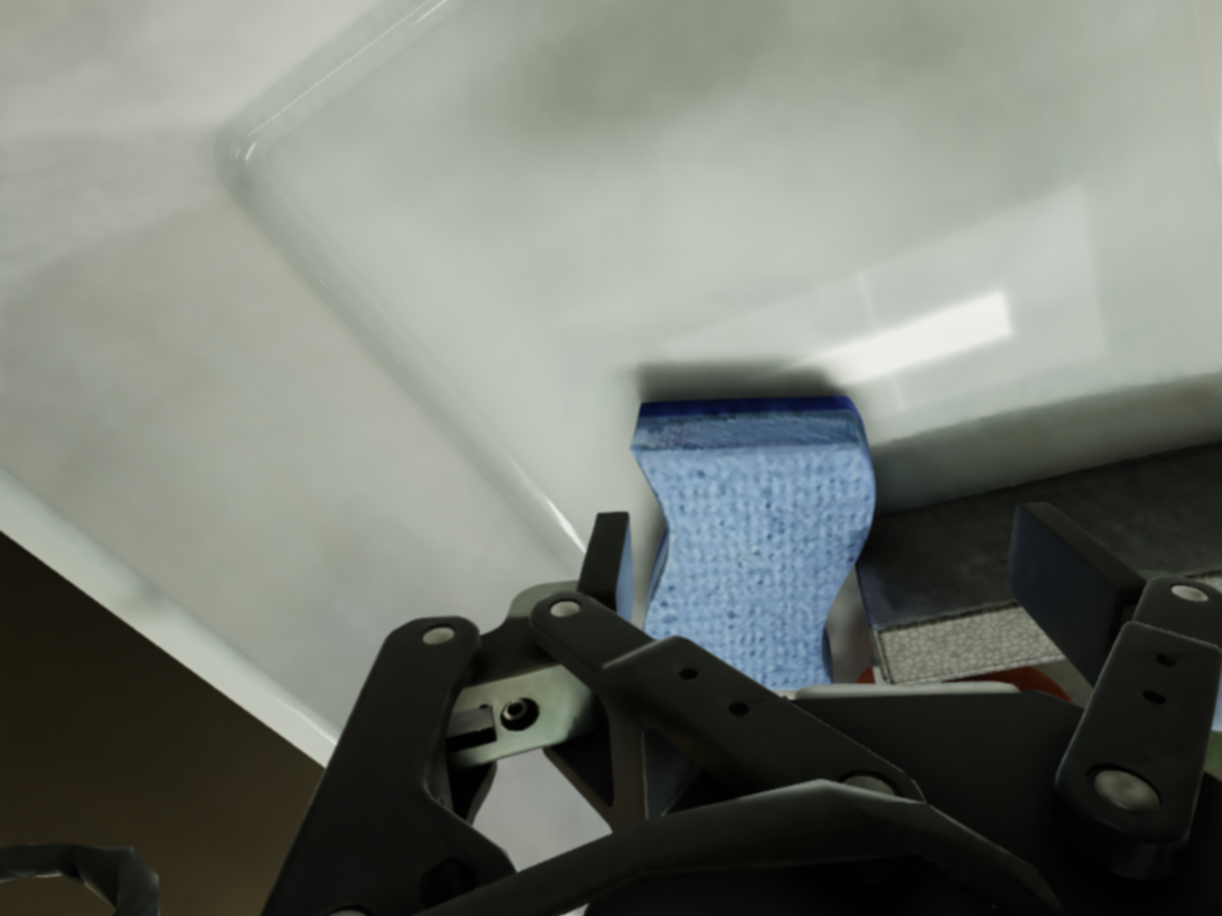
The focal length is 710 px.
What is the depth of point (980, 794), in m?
0.08
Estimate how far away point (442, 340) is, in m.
0.21
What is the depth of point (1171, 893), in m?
0.07
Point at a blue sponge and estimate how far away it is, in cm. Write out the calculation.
Pixel: (803, 520)
Endpoints: (659, 546), (864, 541)
Span in pixels = sqrt((864 - 659)^2 + (546 - 541)^2) = 205 px
True span ≈ 6.5 cm
Depth = focal length * true span / span in pixels = 710 * 6.5 / 205 = 22.5 cm
